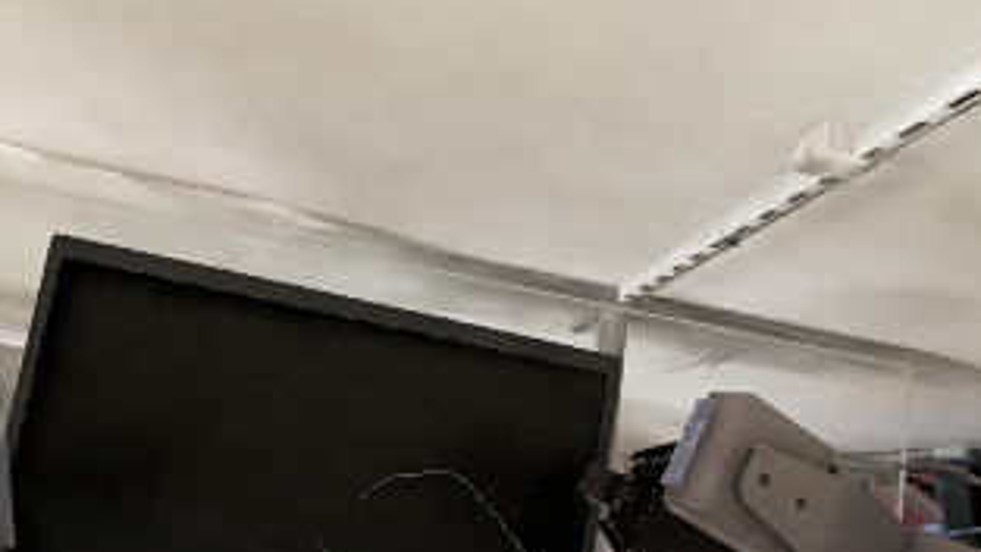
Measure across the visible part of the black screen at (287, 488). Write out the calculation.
True span ≈ 32.0 cm
Edges: (19, 435), (582, 547)
Span in the image = √((582 − 19)² + (547 − 435)²) = 574 px
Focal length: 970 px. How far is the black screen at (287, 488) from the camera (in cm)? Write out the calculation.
Distance = focal length × true span ÷ span in the image = 970 × 32.0 ÷ 574 = 54.1 cm
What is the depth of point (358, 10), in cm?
32.7
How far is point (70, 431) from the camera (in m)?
0.52
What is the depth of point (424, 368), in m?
0.57
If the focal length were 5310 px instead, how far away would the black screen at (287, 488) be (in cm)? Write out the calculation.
Distance = focal length × true span ÷ span in the image = 5310 × 32.0 ÷ 574 = 296.0 cm
